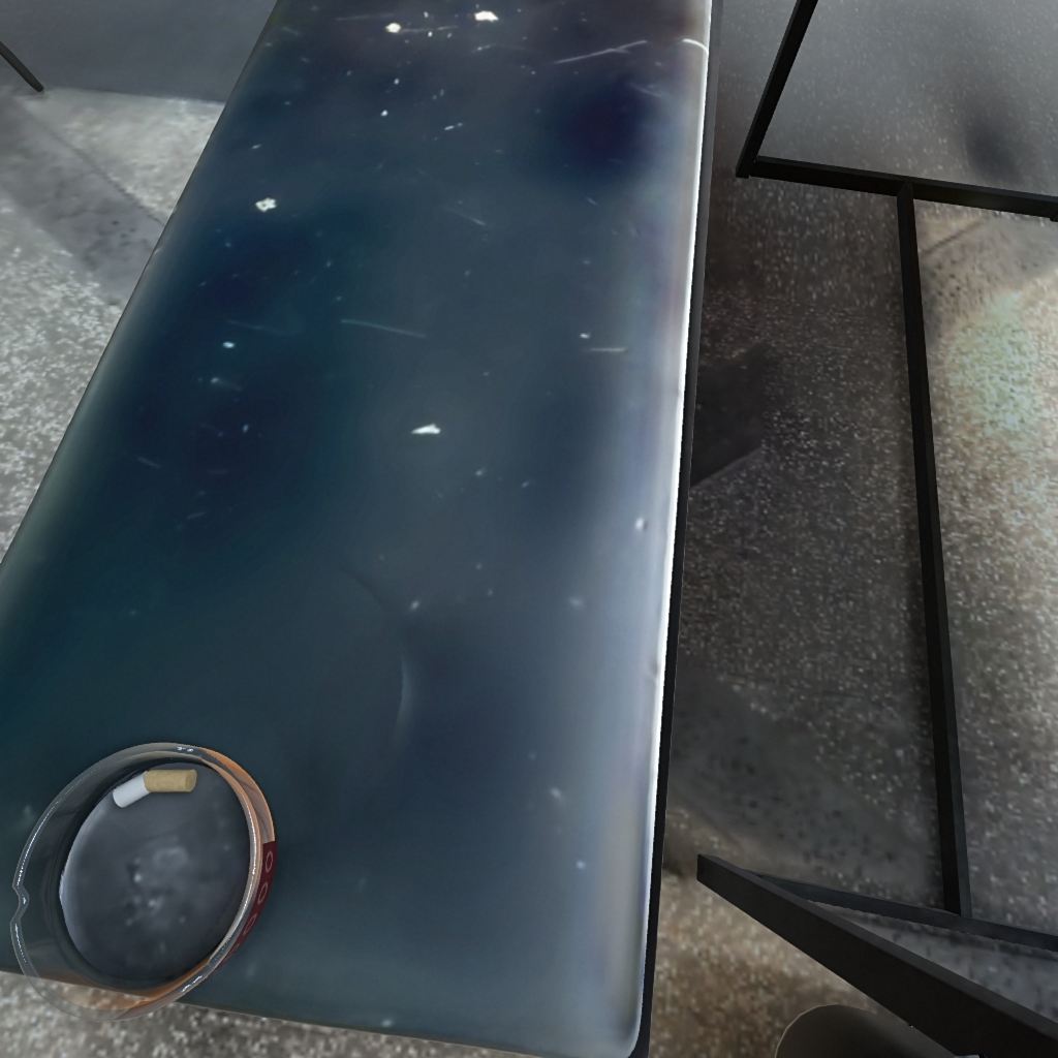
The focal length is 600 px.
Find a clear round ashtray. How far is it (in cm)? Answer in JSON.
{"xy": [136, 921], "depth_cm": 28.2}
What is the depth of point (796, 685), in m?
0.798
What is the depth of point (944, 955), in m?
0.687
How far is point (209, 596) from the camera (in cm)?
34.4
